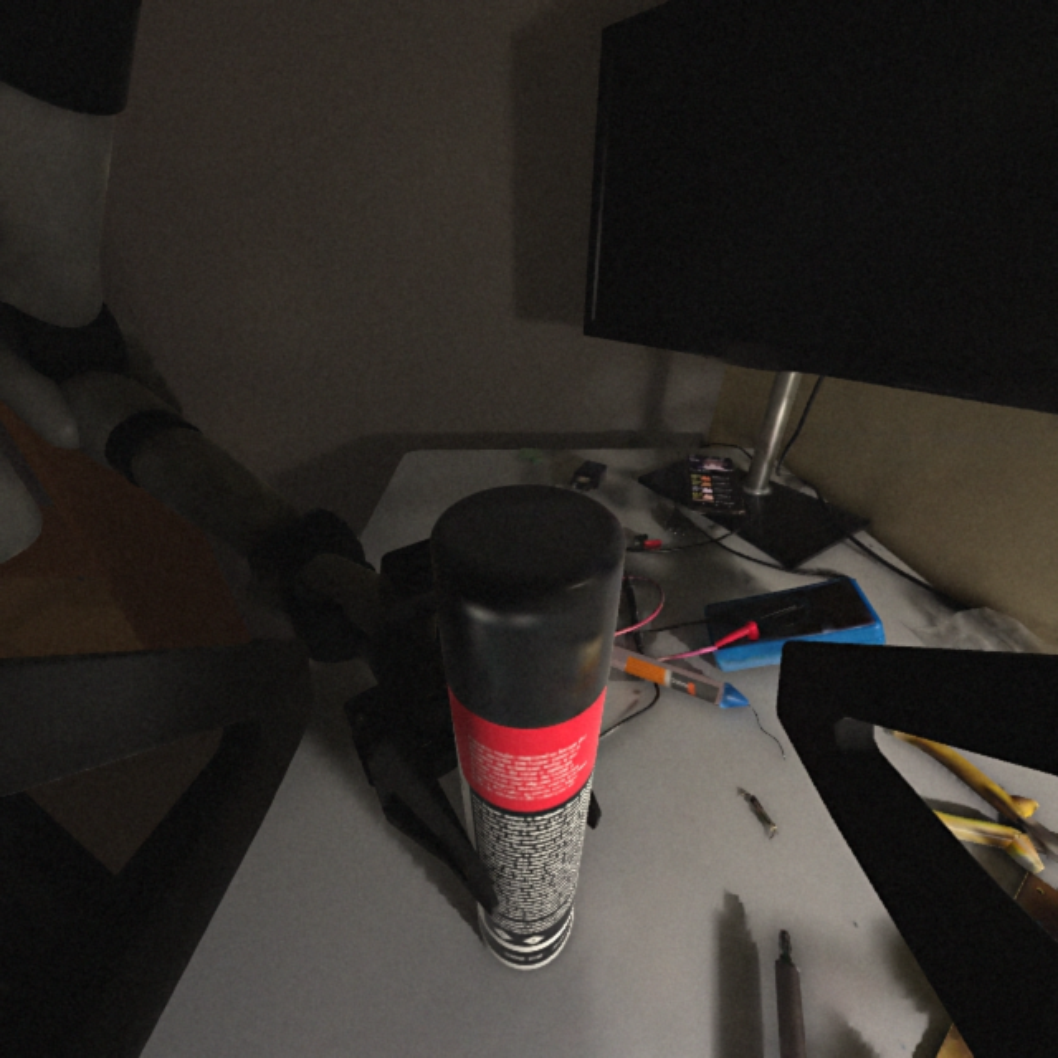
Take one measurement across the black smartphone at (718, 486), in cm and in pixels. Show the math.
Actual size ≈ 7.5 cm
Edges: (686, 486), (738, 486)
Size in pixels = 738 − 686 = 52 px
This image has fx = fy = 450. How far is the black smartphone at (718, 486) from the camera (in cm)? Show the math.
Depth = focal length × actual size ÷ size in pixels = 450 × 7.5 ÷ 52 = 64.9 cm
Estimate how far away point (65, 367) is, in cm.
34.8
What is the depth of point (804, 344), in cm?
46.1
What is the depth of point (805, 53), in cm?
38.5
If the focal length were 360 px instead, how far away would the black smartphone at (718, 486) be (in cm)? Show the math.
Depth = focal length × actual size ÷ size in pixels = 360 × 7.5 ÷ 52 = 51.9 cm
